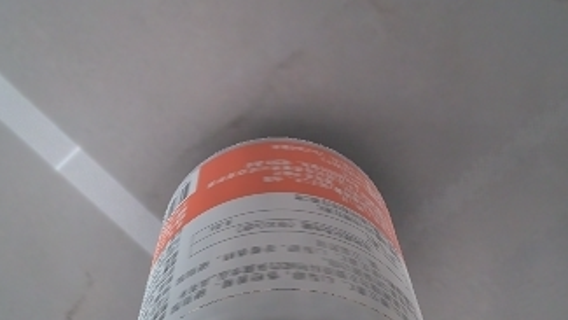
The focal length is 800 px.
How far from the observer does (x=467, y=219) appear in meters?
0.16

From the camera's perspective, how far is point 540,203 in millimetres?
158

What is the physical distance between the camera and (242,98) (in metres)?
0.15

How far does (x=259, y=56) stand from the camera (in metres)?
0.15

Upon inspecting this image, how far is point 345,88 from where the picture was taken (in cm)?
15.0

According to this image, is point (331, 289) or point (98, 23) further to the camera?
point (98, 23)

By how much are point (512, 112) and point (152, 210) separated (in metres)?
0.07

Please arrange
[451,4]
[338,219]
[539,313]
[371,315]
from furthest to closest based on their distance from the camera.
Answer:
[539,313] > [451,4] > [338,219] > [371,315]

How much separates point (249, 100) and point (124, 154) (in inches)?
1.06

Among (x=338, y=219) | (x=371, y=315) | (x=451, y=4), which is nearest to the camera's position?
(x=371, y=315)

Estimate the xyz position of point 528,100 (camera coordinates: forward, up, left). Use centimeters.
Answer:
(15.0, 1.1, -4.6)

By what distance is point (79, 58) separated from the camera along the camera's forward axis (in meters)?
0.15

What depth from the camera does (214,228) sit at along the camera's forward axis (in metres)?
0.12

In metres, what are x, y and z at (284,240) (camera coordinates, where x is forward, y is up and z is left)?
(0.107, -0.011, 0.000)

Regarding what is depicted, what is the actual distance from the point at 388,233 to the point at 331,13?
43mm

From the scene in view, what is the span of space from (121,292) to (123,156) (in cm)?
3.1

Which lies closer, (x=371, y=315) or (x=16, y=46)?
(x=371, y=315)

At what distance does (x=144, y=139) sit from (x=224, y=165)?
0.089ft

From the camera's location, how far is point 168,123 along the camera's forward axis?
15.4 cm

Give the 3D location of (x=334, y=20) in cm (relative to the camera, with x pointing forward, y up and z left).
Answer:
(14.6, 2.5, -0.9)

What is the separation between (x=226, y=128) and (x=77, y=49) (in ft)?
0.10

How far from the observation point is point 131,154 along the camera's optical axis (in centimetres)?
15.7

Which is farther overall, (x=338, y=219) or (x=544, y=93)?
(x=544, y=93)
